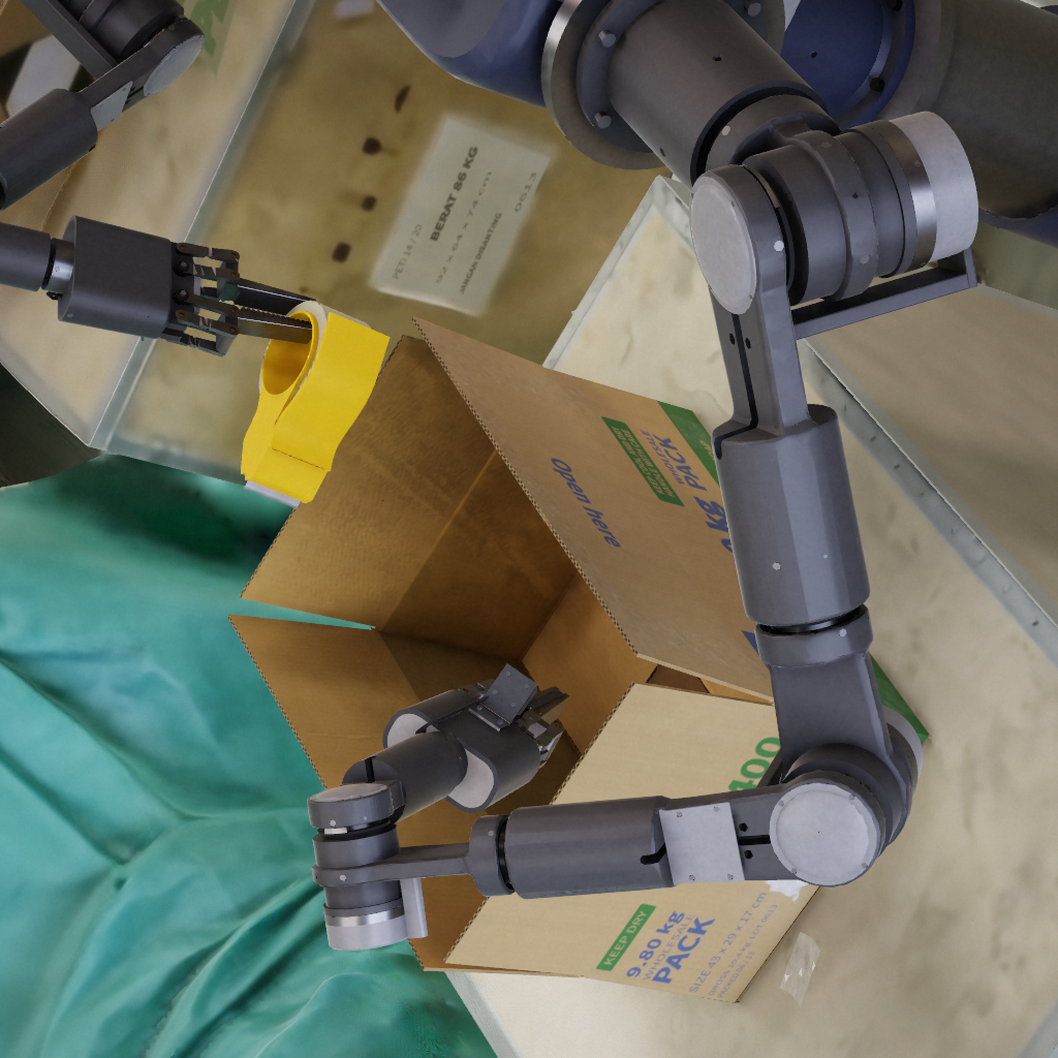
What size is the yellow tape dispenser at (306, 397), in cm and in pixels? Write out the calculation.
Real size: about 16.2 cm
Edge pixels: (265, 495), (343, 313)
Apparent size = sqrt((343 - 265)^2 + (495 - 313)^2) = 198 px
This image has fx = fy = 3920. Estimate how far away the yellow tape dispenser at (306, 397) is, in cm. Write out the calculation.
Depth = focal length * real size / apparent size = 3920 * 16.2 / 198 = 320.7 cm
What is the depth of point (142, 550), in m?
4.18
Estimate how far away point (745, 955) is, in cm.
314.7
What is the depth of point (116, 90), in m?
3.19
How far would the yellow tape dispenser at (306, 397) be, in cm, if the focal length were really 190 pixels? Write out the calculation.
Depth = focal length * real size / apparent size = 190 * 16.2 / 198 = 15.5 cm
